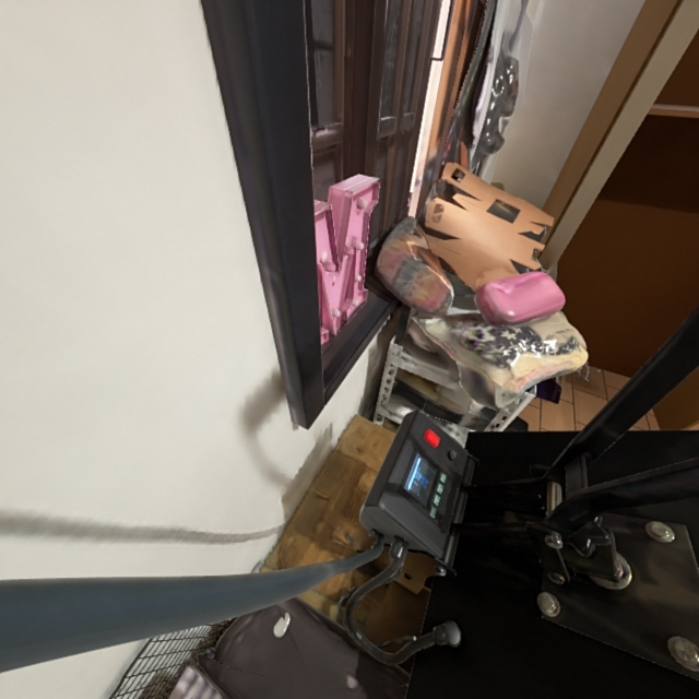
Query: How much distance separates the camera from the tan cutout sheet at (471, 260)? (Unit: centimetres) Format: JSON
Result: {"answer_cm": 55.3}
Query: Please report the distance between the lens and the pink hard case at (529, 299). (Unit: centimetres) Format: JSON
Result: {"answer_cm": 48.1}
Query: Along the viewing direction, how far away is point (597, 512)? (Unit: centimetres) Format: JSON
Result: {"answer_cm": 21.3}
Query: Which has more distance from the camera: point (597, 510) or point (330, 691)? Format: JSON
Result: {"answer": "point (330, 691)"}
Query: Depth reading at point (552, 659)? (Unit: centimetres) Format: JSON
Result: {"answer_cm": 27.8}
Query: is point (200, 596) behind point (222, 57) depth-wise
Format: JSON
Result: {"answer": false}
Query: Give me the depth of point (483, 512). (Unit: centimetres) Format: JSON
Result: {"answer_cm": 40.7}
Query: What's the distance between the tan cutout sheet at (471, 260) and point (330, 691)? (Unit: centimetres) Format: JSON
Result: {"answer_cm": 71.0}
